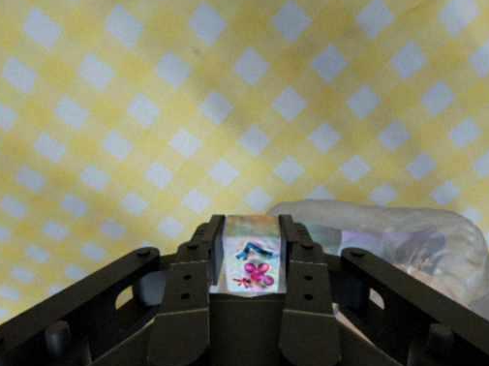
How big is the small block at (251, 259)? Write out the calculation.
True span: about 4.5 cm
Edges: (251, 214), (251, 291)
Apparent span = 291 - 214 = 77 px
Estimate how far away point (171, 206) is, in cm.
34.2
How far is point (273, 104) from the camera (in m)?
0.284
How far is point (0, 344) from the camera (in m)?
0.064
